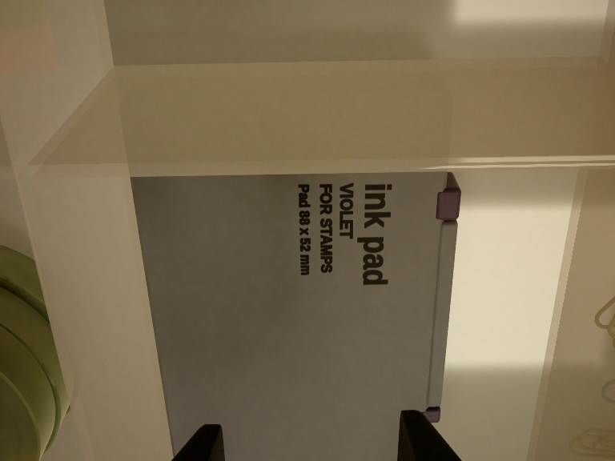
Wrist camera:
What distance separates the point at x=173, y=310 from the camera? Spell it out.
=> fifteen centimetres
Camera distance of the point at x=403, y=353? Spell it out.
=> sixteen centimetres
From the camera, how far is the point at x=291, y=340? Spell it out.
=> fifteen centimetres
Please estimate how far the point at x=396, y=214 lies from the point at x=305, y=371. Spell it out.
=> four centimetres
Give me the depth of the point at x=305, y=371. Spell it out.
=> sixteen centimetres
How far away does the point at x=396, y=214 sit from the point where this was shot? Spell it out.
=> fourteen centimetres
